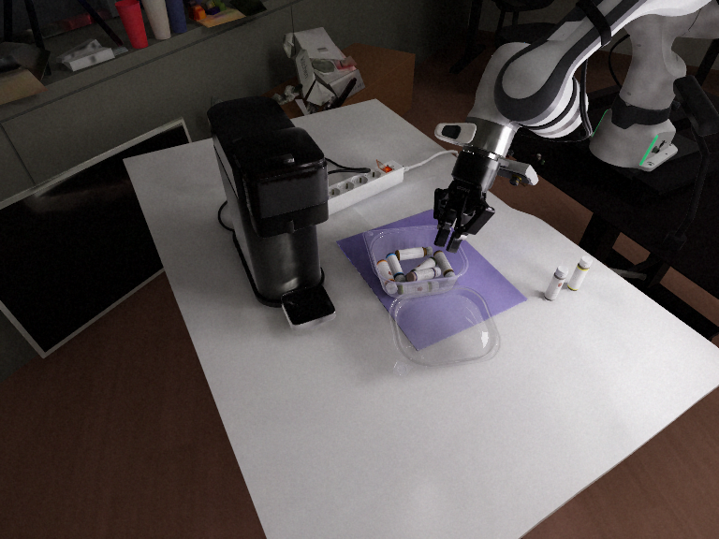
camera distance: the cream beaker near (154, 7) less than the white power strip near (357, 187)? Format: JSON
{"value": false}
Need depth of the black drip tray near (302, 293) from the camera. Measure in inches. Format: JSON
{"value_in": 33.7}
how far away is the white power strip near (357, 187) from the cream beaker near (154, 7)
Measure in inches. Format: JSON
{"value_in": 44.6}
The black coffee machine near (284, 163) and the spot at (710, 335): distance? Measure in inches. Format: JSON
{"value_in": 69.6}
